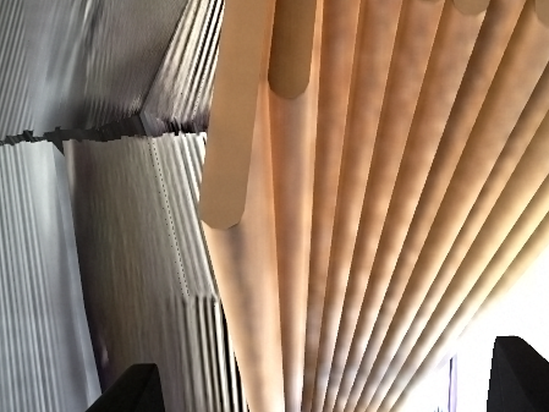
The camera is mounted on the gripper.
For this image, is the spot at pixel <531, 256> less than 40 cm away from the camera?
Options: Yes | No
Yes
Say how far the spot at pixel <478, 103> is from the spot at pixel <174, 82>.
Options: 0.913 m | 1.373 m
0.913 m
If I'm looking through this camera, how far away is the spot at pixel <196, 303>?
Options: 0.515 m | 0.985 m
0.985 m
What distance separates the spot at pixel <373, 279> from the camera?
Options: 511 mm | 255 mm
255 mm
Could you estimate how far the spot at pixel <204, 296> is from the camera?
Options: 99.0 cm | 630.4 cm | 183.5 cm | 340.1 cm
99.0 cm
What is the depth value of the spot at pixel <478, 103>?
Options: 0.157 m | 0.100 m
0.157 m
